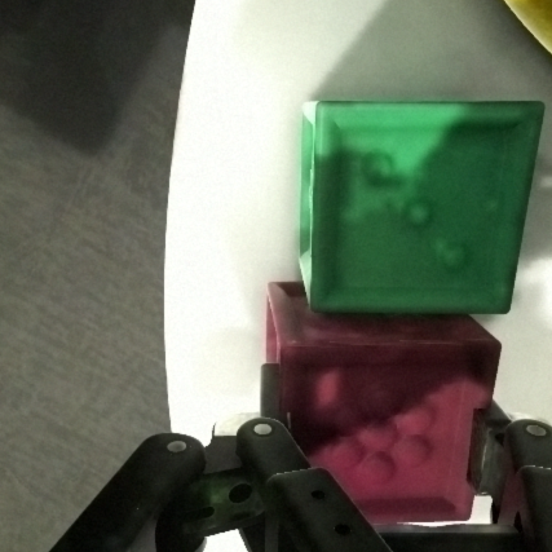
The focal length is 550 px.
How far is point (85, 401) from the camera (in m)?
1.055
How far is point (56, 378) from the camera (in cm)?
103.9
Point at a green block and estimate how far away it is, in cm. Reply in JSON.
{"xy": [436, 171], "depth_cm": 13.9}
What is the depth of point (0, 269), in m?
0.970
